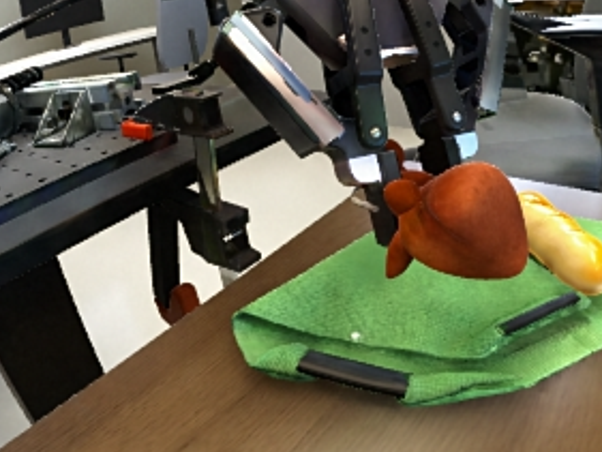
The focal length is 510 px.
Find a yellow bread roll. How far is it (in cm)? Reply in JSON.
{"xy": [553, 238], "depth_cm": 25.6}
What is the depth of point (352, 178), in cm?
18.9
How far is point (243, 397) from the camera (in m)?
0.216
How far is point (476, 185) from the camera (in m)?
0.164
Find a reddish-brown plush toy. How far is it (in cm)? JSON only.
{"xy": [480, 211], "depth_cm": 16.2}
